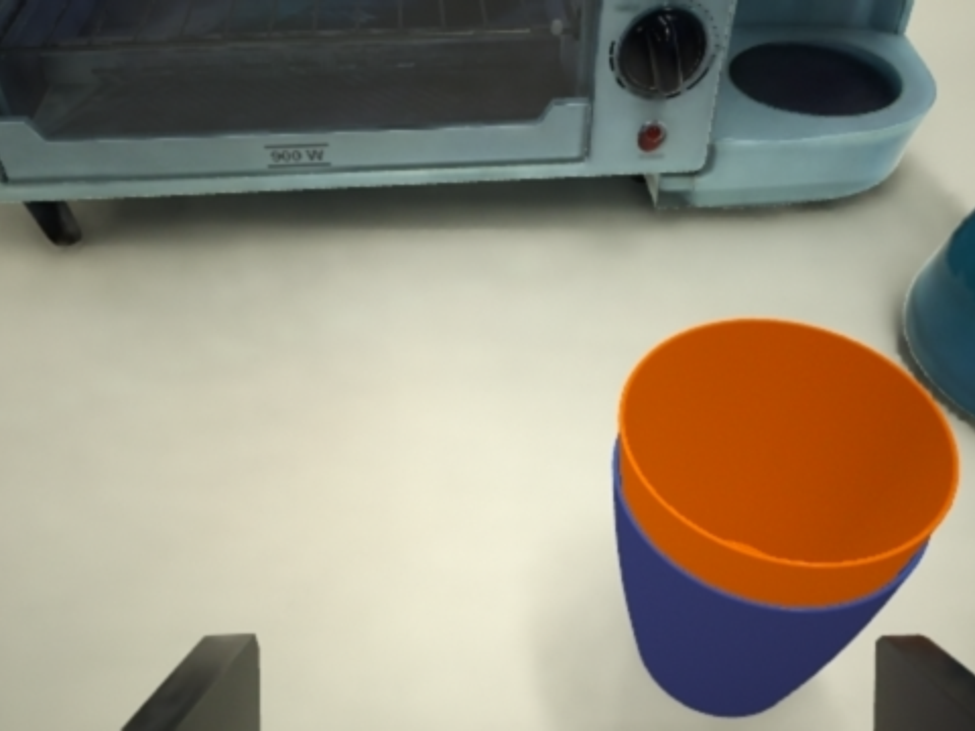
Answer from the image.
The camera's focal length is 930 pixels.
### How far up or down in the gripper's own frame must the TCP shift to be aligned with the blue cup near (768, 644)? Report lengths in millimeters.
22 millimetres down

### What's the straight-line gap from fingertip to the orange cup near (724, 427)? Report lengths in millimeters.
about 137 millimetres

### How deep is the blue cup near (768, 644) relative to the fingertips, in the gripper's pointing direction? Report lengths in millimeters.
about 70 millimetres

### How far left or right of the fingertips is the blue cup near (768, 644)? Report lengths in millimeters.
53 millimetres right

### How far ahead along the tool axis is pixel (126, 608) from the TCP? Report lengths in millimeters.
about 146 millimetres

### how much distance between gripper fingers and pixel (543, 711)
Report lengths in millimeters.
about 136 millimetres

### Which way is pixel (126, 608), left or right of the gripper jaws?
left

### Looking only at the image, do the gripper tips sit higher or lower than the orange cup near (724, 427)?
lower

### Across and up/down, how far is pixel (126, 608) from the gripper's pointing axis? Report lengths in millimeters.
128 millimetres left / 39 millimetres down

